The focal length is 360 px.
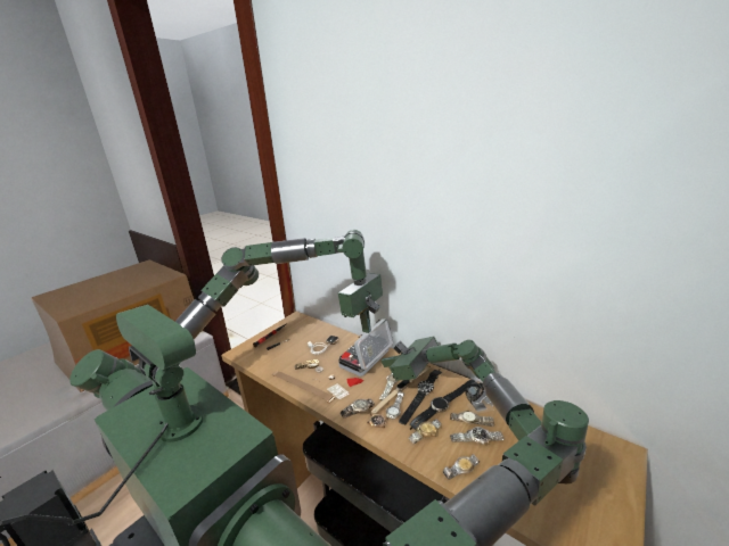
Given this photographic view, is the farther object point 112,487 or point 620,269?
point 112,487

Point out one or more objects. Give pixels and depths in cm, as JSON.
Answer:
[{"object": "black round smartwatch", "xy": [434, 408], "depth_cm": 93.8}, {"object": "gold bezel watch", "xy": [422, 431], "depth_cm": 86.7}, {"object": "clear lidded case", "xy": [375, 341], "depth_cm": 108.3}, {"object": "silver watch", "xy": [461, 462], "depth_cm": 79.1}]

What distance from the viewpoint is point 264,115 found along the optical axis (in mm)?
1167

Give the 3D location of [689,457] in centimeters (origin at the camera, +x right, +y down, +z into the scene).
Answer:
(70.2, 40.0, 76.7)

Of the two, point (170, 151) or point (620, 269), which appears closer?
point (620, 269)

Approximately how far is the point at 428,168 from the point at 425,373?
23.61 inches

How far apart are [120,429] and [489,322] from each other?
2.706 feet

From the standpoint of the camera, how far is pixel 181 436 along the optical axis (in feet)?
1.775

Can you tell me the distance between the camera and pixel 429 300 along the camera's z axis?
3.416 feet

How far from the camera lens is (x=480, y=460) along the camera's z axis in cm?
80.7

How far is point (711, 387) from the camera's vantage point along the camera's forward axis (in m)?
0.698

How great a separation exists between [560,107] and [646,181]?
20.7 centimetres

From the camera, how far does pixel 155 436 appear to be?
21.70 inches

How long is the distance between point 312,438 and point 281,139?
0.938 meters

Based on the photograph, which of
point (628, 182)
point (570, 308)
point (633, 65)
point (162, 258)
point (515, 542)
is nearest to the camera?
point (633, 65)

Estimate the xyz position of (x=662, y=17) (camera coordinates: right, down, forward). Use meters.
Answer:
(0.472, -0.405, 0.562)

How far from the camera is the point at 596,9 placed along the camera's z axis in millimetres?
605

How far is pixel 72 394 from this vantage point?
165.6cm
